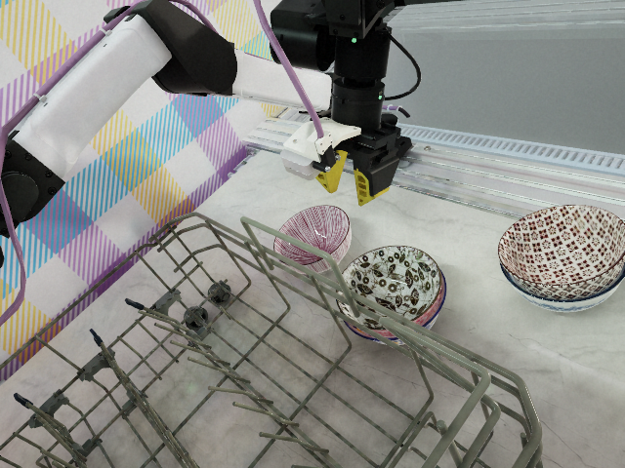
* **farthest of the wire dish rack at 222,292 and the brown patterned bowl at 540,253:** The wire dish rack.
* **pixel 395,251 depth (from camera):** 0.551 m.
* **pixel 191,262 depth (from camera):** 0.804 m.
